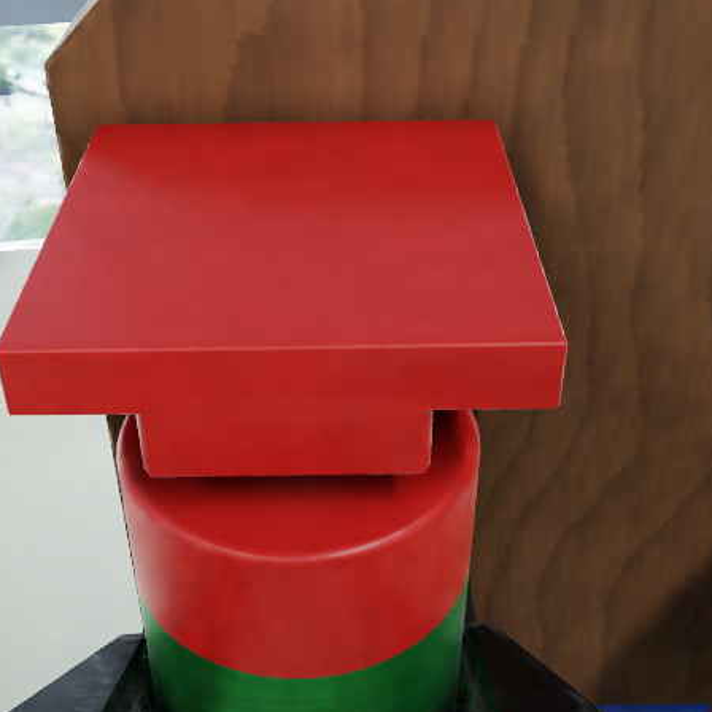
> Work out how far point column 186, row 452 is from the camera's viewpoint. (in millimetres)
64 millimetres.
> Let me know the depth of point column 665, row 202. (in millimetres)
91 millimetres.
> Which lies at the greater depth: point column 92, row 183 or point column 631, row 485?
Point column 631, row 485.
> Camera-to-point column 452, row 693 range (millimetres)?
84 millimetres.
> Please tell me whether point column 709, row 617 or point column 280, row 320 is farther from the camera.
Point column 709, row 617.
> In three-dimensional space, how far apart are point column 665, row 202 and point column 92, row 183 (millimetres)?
48 millimetres.
